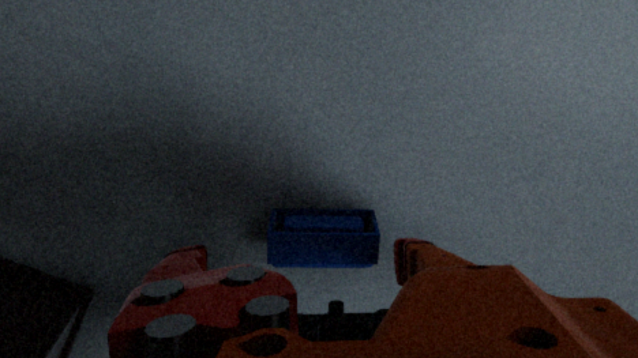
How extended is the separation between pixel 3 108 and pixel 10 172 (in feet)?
0.063

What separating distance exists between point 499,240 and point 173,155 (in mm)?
106

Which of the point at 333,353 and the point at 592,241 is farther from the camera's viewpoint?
the point at 592,241

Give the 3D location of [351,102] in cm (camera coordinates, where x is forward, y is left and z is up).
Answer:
(13.7, -1.0, 2.3)

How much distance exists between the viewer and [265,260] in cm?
15.8

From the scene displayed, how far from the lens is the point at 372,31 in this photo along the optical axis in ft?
0.423

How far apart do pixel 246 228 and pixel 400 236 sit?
4.9 centimetres

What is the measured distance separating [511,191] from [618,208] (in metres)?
0.037

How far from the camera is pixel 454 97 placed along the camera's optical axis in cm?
13.6

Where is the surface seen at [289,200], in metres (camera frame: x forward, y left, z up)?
(0.150, 0.008, -0.005)

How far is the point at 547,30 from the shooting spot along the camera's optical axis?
12.8 centimetres

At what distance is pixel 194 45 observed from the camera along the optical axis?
0.131 metres

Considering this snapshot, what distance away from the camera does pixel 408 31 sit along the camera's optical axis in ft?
0.423

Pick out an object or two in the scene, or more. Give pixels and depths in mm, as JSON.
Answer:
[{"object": "blue rectangular block", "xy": [315, 238], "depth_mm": 137}]

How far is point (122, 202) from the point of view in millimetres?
150

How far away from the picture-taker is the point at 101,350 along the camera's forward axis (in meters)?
0.171
